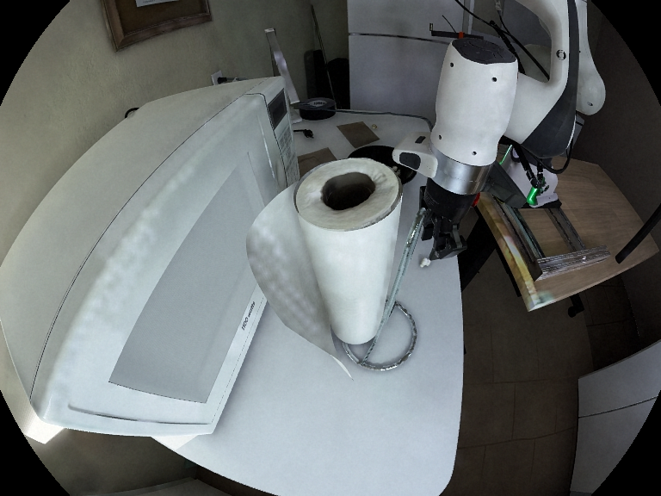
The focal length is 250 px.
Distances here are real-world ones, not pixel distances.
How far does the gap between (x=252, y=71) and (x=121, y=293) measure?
123.0 centimetres

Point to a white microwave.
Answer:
(175,195)

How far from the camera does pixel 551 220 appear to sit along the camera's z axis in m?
0.524

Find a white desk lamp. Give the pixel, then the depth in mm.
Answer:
(293,95), 720 mm

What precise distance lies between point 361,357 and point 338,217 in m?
0.292

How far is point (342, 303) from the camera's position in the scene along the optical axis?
0.831ft

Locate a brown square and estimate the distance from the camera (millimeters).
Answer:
(356, 133), 794 millimeters

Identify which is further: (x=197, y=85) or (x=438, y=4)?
(x=438, y=4)

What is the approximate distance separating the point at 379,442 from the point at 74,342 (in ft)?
1.279

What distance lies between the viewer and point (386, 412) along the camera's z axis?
318 millimetres

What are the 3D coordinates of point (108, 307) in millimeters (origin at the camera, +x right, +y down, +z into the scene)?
(-164, 44, 127)

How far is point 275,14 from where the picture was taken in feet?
3.172

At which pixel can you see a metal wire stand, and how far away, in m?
(411, 233), 0.167 m

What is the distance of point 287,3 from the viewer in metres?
1.034

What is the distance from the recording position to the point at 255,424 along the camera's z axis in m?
0.312

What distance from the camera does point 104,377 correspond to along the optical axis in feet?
0.389

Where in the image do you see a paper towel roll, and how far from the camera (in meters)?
(330,217), 0.168 meters

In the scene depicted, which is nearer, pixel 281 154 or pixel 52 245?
pixel 52 245

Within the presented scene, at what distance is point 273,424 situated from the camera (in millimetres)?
313

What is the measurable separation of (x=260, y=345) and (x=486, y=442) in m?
1.163

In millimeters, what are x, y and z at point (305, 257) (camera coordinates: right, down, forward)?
(-27, 10, 275)

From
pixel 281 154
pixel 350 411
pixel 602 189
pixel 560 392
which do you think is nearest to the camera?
pixel 350 411
